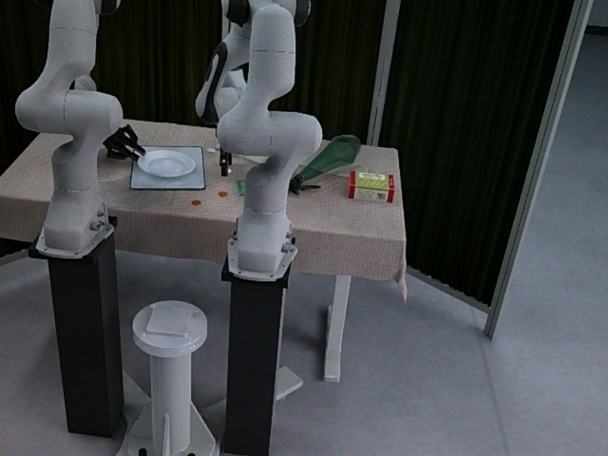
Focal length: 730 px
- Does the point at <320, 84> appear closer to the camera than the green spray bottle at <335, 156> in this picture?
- nope
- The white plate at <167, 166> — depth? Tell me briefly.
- 2.34m.
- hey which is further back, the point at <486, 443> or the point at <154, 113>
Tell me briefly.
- I'd go with the point at <154, 113>.
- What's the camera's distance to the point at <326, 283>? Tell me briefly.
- The camera is 3.12m from the point at <326, 283>.
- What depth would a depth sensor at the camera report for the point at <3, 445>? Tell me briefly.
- About 2.25m from the camera.
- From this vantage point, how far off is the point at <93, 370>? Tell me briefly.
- Somewhere near 2.16m.
